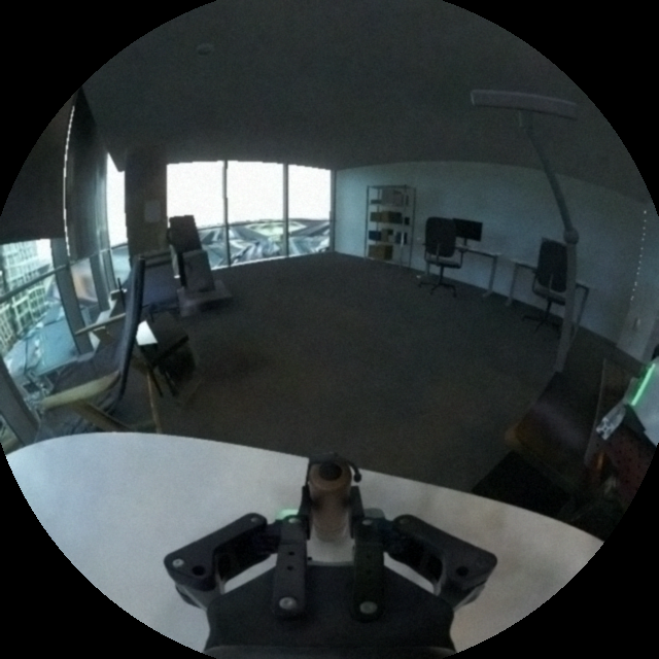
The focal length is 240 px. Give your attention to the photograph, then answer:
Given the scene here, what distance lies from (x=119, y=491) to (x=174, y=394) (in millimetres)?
1372

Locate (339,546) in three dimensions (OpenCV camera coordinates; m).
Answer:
(0.008, 0.174, 0.137)

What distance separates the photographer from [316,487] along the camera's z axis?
0.110 metres

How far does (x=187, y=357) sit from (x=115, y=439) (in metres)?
1.469

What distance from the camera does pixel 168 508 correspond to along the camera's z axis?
14.4 centimetres

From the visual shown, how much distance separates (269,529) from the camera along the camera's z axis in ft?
0.294

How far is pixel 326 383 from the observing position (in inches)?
57.92

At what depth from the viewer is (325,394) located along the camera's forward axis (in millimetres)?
1375

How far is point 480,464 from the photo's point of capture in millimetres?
865

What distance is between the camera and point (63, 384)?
0.643 metres

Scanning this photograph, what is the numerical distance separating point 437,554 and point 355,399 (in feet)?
4.338

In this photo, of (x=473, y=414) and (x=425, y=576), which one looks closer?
(x=425, y=576)

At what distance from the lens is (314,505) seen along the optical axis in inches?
4.74

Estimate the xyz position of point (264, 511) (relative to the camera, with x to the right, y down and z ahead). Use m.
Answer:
(-0.058, 0.160, 0.163)

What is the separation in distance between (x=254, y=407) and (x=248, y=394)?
119mm

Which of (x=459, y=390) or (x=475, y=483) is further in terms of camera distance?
(x=459, y=390)

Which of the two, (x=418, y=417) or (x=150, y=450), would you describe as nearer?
(x=150, y=450)
